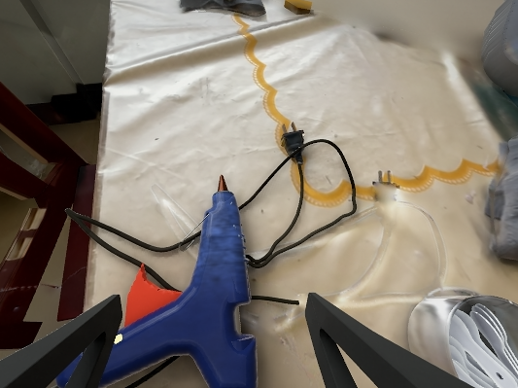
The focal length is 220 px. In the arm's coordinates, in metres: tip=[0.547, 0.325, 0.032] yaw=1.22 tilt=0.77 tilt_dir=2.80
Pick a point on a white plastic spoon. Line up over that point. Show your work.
White plastic spoon: pixel (477, 355)
Where the gripper would land: (216, 301)
Gap right in the image ≈ 0.224 m
Gap up in the image ≈ -0.039 m
Image right, in the arm's axes = (cos(yaw), sin(yaw)) = (cos(1.22), sin(1.22)) = (0.344, 0.939)
Image up, in the arm's axes = (-sin(yaw), cos(yaw)) = (-0.939, 0.344)
Move = gap right · image right + gap up · image up = 0.224 · (0.344, 0.939) + (-0.039) · (-0.939, 0.344) = (0.114, 0.197) m
Goal = tip + move = (0.547, 0.325) + (0.114, 0.197) = (0.661, 0.522) m
Distance to move = √(0.114² + 0.197²) = 0.228 m
Lined up already (within 0.02 m)? 0.228 ≥ 0.02, so no
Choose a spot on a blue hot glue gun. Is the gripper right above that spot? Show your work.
Blue hot glue gun: pixel (146, 341)
Where the gripper would land: (216, 301)
Gap right in the image ≈ -0.052 m
Gap up in the image ≈ -0.027 m
Image right, in the arm's axes = (cos(yaw), sin(yaw)) = (cos(1.22), sin(1.22)) = (0.344, 0.939)
Image up, in the arm's axes = (-sin(yaw), cos(yaw)) = (-0.939, 0.344)
Move = gap right · image right + gap up · image up = -0.052 · (0.344, 0.939) + (-0.027) · (-0.939, 0.344) = (0.007, -0.058) m
Goal = tip + move = (0.547, 0.325) + (0.007, -0.058) = (0.554, 0.267) m
Distance to move = √(0.007² + (-0.058)²) = 0.058 m
Lined up (within 0.02 m)? 0.058 ≥ 0.02, so no
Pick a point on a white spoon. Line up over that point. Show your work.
White spoon: pixel (478, 309)
Where the gripper would land: (216, 301)
Gap right in the image ≈ 0.241 m
Gap up in the image ≈ -0.006 m
Image right, in the arm's axes = (cos(yaw), sin(yaw)) = (cos(1.22), sin(1.22)) = (0.344, 0.939)
Image up, in the arm's axes = (-sin(yaw), cos(yaw)) = (-0.939, 0.344)
Move = gap right · image right + gap up · image up = 0.241 · (0.344, 0.939) + (-0.006) · (-0.939, 0.344) = (0.089, 0.224) m
Goal = tip + move = (0.547, 0.325) + (0.089, 0.224) = (0.636, 0.549) m
Distance to move = √(0.089² + 0.224²) = 0.241 m
Lined up already (within 0.02 m)? 0.241 ≥ 0.02, so no
